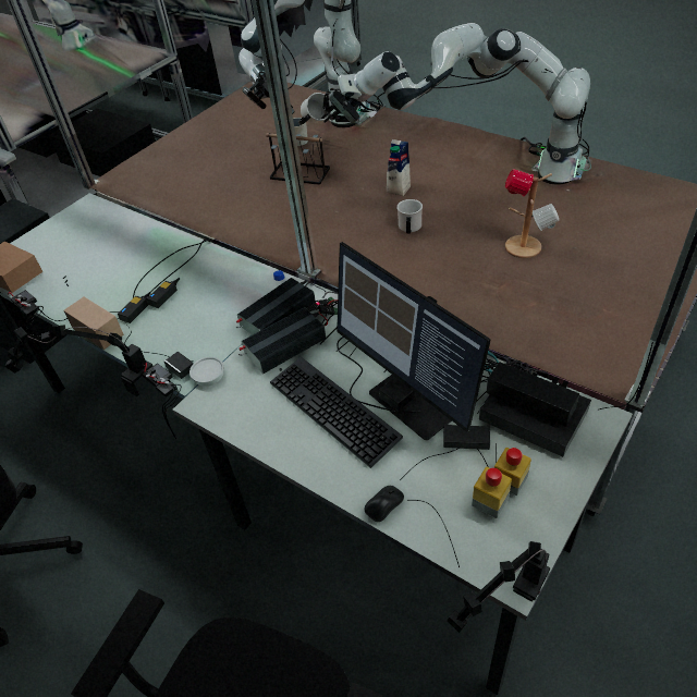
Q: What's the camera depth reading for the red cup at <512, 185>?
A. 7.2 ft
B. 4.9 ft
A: A. 7.2 ft
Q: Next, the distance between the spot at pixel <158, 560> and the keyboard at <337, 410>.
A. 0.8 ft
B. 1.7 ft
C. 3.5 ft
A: C. 3.5 ft
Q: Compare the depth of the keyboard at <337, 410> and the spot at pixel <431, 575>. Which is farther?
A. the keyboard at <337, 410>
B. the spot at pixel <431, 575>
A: B. the spot at pixel <431, 575>
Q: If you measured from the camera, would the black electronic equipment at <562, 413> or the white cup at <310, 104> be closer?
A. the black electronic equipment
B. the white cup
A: A. the black electronic equipment
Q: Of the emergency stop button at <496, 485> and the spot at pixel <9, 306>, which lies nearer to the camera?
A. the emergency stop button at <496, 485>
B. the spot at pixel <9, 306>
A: A. the emergency stop button at <496, 485>
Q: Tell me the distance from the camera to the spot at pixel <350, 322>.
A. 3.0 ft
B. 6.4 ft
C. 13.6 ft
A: B. 6.4 ft
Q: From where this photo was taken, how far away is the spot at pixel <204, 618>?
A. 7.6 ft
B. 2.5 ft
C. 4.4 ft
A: A. 7.6 ft
